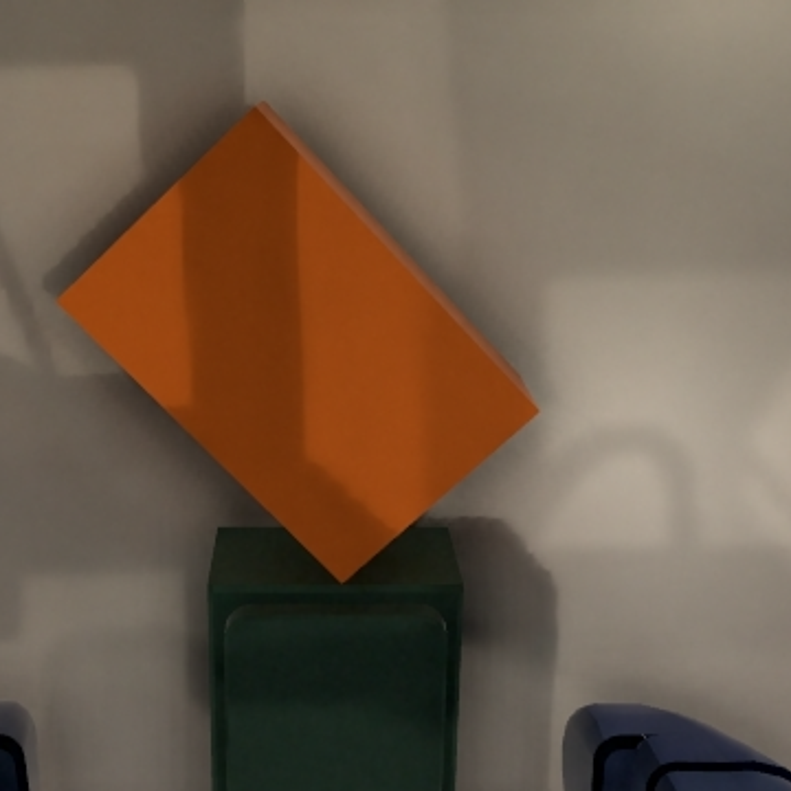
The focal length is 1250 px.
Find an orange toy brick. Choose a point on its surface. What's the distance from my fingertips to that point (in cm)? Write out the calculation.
Where the fingertips would meet: at (334, 745), depth ≈ 7.6 cm
Orange toy brick: at (361, 387), depth ≈ 7.3 cm
Forward = object depth - fingertip depth = 7.3 - 7.6 = -0.3 cm
Right of the fingertips ≈ 0.2 cm
Down from the fingertips ≈ -2.2 cm
Distance = √(forward² + right² + down²) = √((-0.3)² + 0.2² + (-2.2)²) = 2.2 cm
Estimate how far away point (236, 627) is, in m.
0.075
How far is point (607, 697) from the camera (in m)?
0.090
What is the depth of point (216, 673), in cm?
7.8
